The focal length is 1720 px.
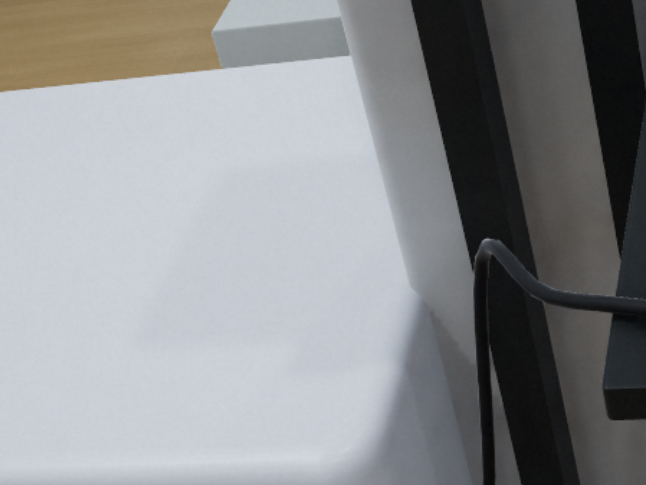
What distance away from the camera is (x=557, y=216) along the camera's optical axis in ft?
2.94

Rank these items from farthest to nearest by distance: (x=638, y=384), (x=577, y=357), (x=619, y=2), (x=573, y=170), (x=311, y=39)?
(x=311, y=39) → (x=577, y=357) → (x=573, y=170) → (x=619, y=2) → (x=638, y=384)

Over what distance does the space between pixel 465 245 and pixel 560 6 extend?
0.15m

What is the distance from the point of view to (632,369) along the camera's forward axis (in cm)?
66.0

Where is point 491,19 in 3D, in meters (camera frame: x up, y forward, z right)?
(0.109, 0.839, 0.082)

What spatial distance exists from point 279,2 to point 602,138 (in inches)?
28.80

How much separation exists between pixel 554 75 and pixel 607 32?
0.125 feet

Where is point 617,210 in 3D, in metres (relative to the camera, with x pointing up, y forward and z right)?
(0.016, 0.879, 0.151)

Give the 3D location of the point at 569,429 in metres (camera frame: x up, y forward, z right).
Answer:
(-0.106, 0.976, 0.140)

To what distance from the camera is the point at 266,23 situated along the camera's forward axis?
1515mm

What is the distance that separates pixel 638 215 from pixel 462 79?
0.399ft

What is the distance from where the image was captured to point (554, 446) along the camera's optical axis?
0.94 m

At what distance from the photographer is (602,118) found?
0.85 metres

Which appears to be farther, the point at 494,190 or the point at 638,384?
the point at 494,190

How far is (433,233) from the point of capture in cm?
92.0

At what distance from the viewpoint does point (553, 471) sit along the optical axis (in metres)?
0.95

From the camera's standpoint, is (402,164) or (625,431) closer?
(402,164)

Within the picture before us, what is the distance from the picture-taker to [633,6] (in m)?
0.83

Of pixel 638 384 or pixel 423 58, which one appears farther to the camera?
pixel 423 58

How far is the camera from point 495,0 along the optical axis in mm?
832

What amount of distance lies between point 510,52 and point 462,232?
113 mm

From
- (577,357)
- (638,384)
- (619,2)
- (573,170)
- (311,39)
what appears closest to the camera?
(638,384)

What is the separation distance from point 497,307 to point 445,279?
5.1 centimetres
